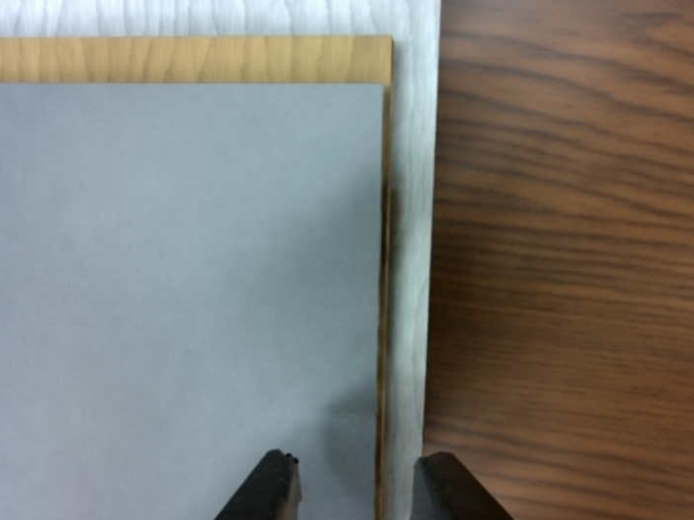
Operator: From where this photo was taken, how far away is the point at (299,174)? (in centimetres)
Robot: about 10 cm
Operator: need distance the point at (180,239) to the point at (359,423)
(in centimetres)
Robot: about 5 cm
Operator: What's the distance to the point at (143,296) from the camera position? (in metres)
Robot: about 0.11 m
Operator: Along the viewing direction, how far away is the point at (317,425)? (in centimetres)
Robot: about 11 cm
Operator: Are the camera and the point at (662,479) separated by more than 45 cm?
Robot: no
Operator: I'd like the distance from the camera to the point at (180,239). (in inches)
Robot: about 4 in
